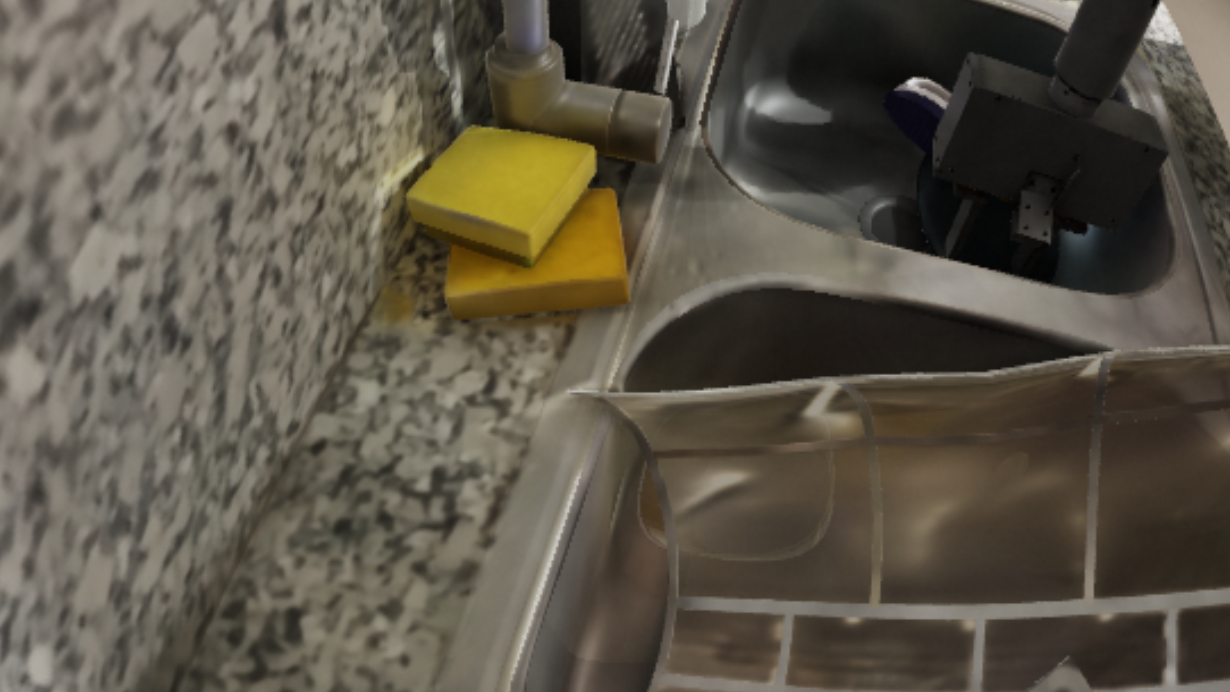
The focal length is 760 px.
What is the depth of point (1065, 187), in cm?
45.9
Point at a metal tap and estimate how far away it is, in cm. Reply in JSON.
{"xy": [591, 121], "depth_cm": 43.1}
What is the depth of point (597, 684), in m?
0.439
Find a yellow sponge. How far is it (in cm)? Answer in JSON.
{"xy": [527, 171], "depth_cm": 41.9}
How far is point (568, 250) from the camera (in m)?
0.425
